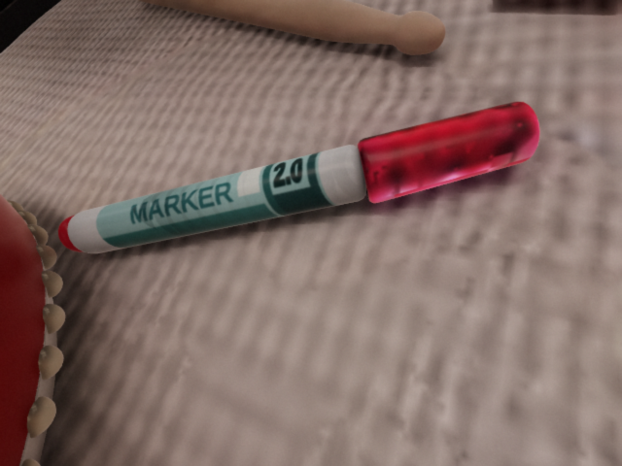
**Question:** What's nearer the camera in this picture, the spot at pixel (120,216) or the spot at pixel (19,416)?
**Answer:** The spot at pixel (19,416).

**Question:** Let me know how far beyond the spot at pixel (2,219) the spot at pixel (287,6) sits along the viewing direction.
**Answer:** 4.5cm.

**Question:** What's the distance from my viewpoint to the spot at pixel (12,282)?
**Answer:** 7.3cm.

